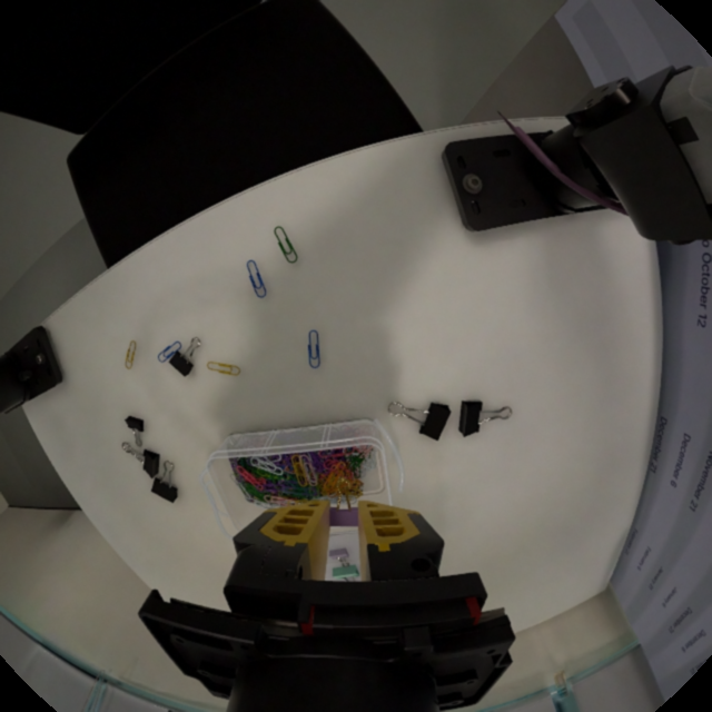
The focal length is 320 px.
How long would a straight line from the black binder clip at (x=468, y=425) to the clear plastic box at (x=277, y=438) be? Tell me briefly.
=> Looks like 157 millimetres.
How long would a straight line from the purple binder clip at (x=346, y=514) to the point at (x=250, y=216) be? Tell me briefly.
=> Looks like 209 millimetres.
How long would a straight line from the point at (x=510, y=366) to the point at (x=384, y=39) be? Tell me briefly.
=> Looks like 1199 millimetres.
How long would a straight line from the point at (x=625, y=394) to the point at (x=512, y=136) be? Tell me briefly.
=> Looks like 280 millimetres.
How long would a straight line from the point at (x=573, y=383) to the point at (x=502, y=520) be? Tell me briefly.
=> Looks like 170 millimetres.
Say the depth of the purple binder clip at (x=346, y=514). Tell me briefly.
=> Looks like 148 millimetres.
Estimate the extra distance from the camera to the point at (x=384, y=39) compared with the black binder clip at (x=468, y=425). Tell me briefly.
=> I'd say 467 millimetres.
